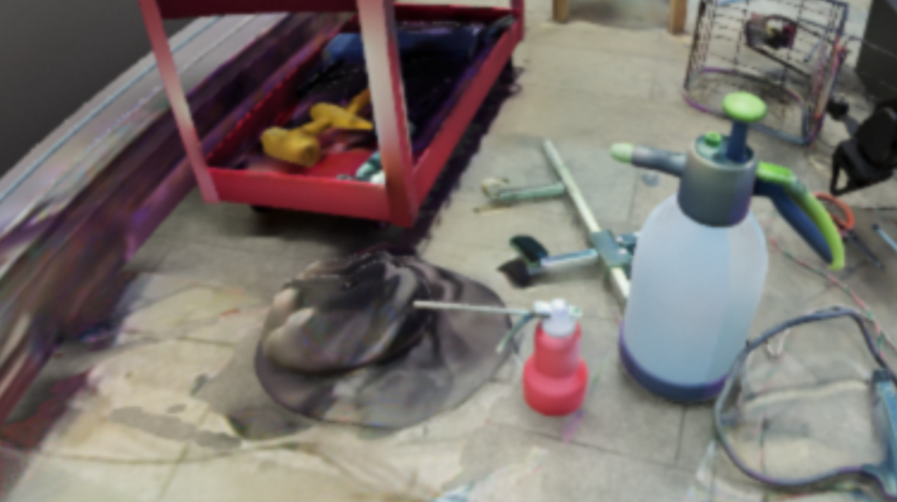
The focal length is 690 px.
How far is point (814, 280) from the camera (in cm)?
91.3
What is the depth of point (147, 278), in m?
0.968
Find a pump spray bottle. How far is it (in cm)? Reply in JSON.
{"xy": [675, 307], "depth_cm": 67.0}
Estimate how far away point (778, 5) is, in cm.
162.8
